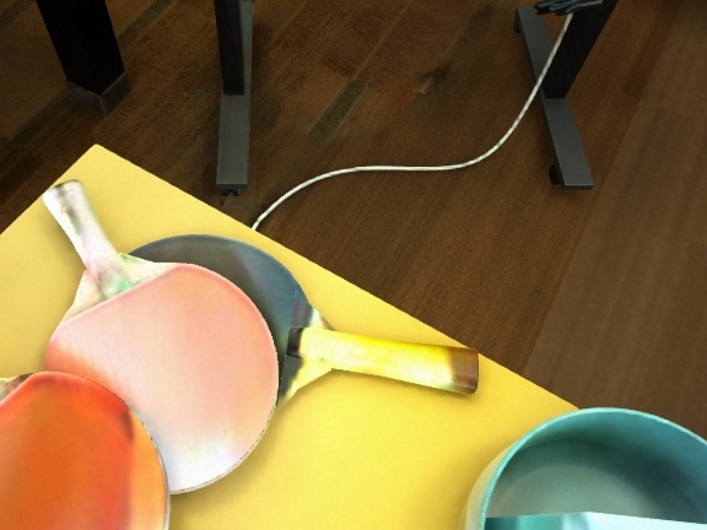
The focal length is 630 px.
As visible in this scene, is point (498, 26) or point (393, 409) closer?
point (393, 409)

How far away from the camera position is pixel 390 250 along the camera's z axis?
138.8cm

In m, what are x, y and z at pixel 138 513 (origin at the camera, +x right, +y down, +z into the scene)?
(-0.117, 0.135, 0.336)

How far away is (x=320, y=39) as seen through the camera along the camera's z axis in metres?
1.69

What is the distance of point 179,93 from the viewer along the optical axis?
155.3 centimetres

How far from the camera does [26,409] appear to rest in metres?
0.36

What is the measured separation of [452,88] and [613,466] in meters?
1.37

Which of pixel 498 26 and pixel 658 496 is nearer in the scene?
pixel 658 496

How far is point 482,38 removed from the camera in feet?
5.73

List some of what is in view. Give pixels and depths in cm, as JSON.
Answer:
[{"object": "pink paddle", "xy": [147, 325], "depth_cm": 40.4}]

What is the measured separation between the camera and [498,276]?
1382mm

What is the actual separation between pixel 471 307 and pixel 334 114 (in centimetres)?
59.6

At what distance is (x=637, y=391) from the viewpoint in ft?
4.21

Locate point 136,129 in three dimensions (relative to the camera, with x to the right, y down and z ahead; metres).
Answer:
(-0.522, -0.327, 1.487)

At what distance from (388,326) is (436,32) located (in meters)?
1.48

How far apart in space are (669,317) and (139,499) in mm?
1300

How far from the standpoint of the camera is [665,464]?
397mm

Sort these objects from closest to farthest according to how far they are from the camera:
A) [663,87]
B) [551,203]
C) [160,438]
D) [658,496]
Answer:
[160,438], [658,496], [551,203], [663,87]
